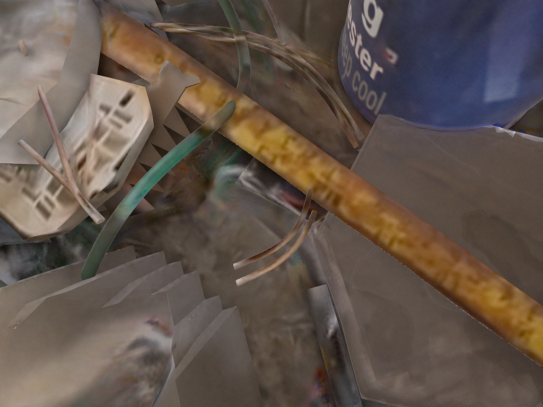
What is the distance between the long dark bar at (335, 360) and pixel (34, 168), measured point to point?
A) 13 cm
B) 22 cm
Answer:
A
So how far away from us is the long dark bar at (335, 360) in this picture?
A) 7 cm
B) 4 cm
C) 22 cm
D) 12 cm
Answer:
D
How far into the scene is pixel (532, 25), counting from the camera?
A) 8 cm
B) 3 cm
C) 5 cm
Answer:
A
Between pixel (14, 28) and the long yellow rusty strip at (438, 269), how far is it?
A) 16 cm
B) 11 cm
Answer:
A
